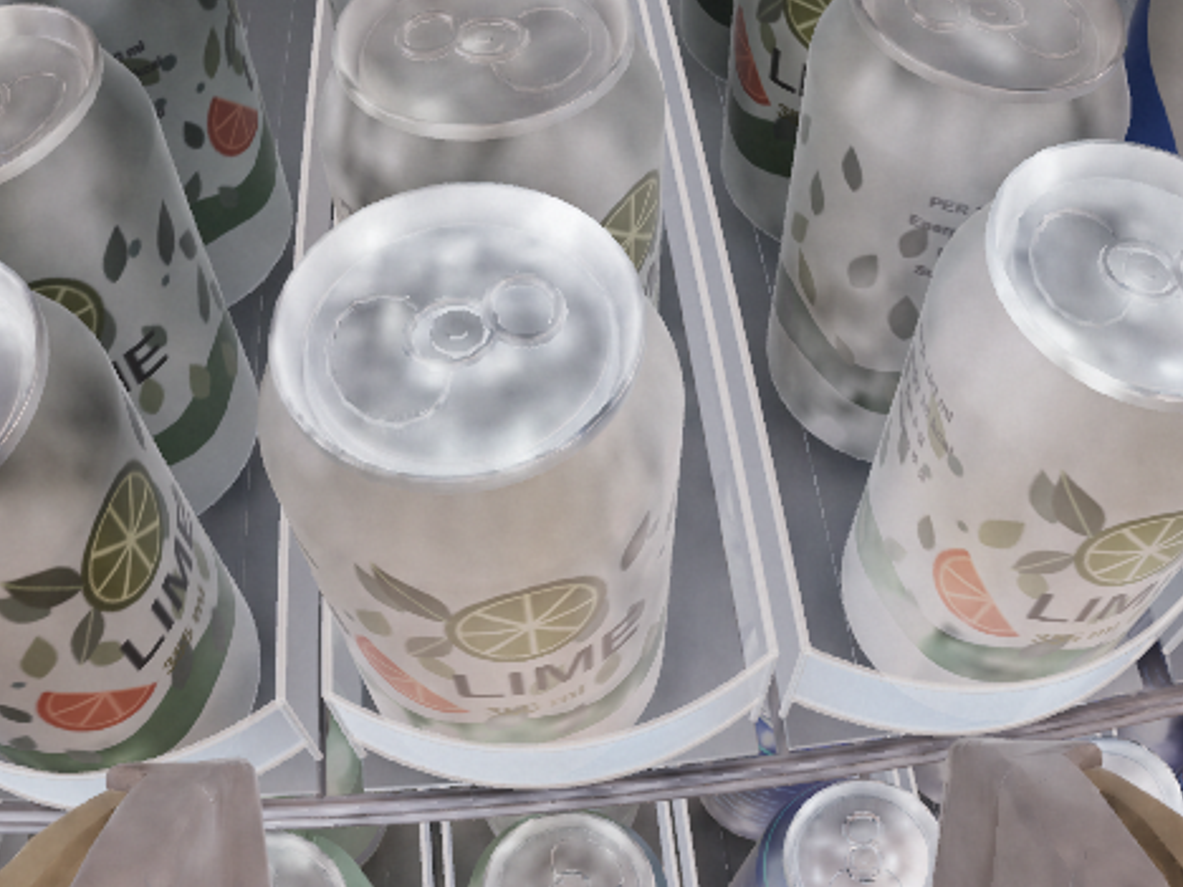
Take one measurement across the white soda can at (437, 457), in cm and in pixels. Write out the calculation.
Actual size ≈ 6.1 cm
Opposite edges: (260, 443), (677, 478)
Size in pixels = sqrt((677 - 260)^2 + (478 - 443)^2) = 418 px
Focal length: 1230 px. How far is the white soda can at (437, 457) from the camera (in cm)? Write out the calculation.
Depth = focal length * actual size / size in pixels = 1230 * 6.1 / 418 = 17.9 cm
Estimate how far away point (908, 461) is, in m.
0.210
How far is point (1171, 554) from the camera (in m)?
0.190
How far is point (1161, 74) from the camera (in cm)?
26.7
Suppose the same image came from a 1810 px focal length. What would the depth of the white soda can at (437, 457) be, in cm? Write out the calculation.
Depth = focal length * actual size / size in pixels = 1810 * 6.1 / 418 = 26.4 cm
